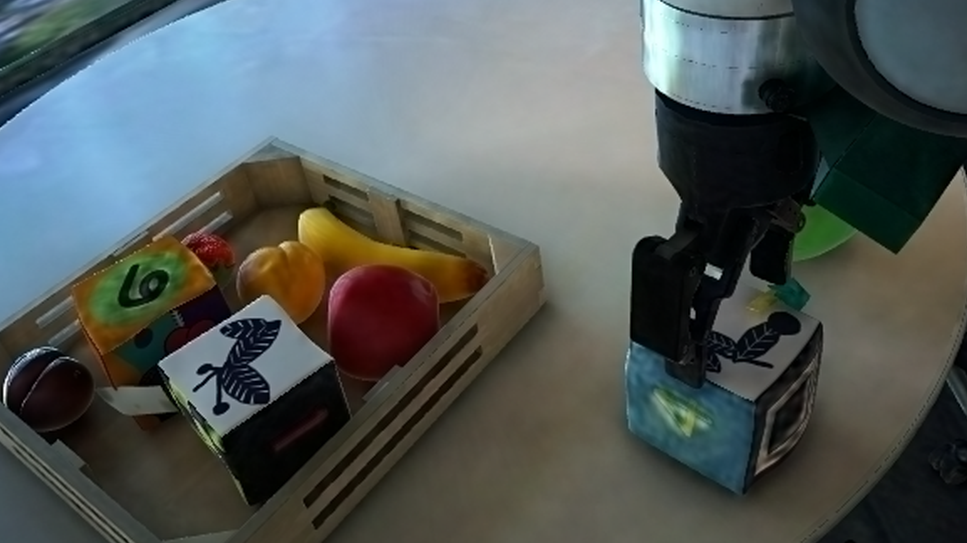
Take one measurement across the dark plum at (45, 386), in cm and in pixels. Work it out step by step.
Real size ≈ 5.5 cm
Opposite edges: (16, 361), (80, 416)
Size in the image = √((80 - 16)² + (416 - 361)²) = 84 px
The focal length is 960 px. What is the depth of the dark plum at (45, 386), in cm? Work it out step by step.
Distance = focal length × real size / size in the image = 960 × 5.5 / 84 = 62.9 cm
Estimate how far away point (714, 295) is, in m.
0.461
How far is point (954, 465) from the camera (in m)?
1.641
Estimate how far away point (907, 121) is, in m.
0.282
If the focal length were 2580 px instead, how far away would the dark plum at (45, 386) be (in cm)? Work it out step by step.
Distance = focal length × real size / size in the image = 2580 × 5.5 / 84 = 168.9 cm
